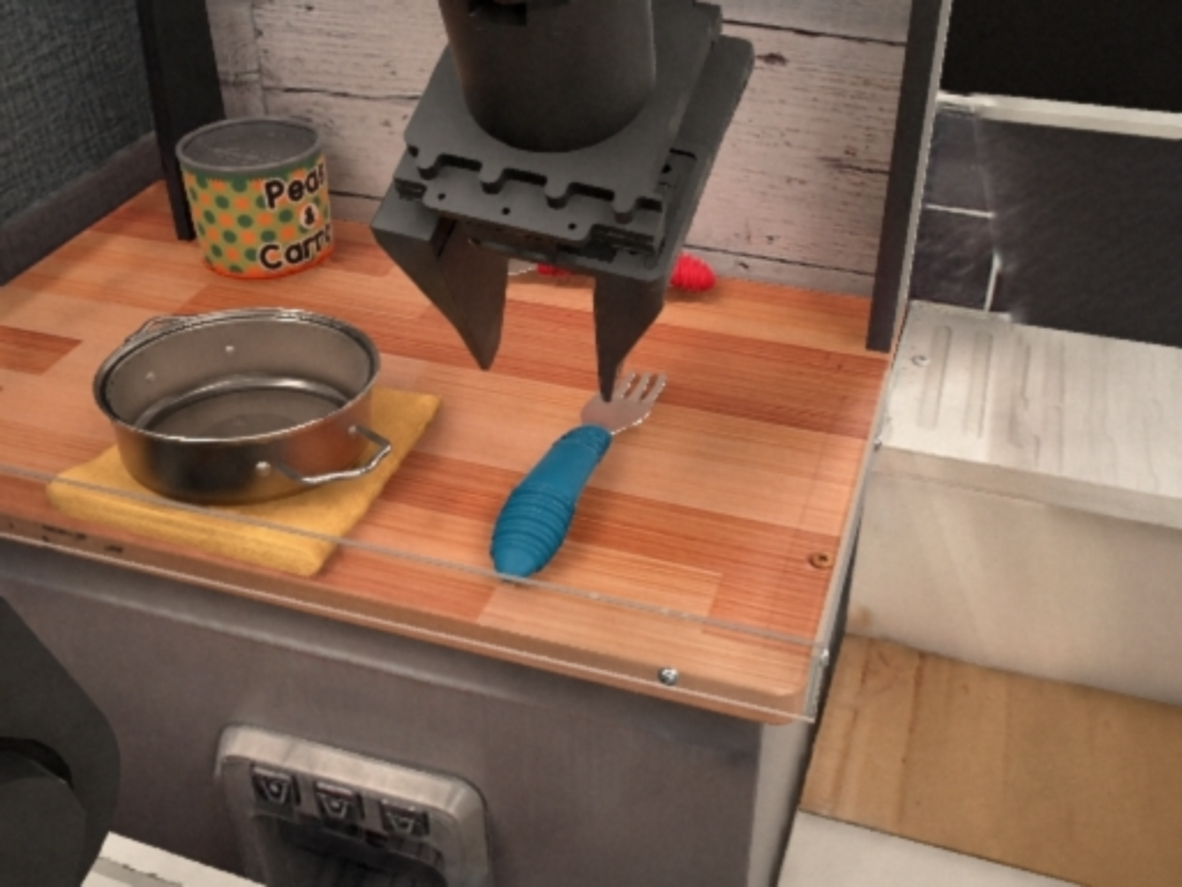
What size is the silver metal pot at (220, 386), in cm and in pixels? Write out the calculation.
True size: about 8.7 cm
Edges: (111, 421), (371, 392)
Apparent size = sqrt((371 - 111)^2 + (421 - 392)^2) = 262 px
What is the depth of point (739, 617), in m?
0.409
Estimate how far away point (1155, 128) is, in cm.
61.2
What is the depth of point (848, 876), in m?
0.550
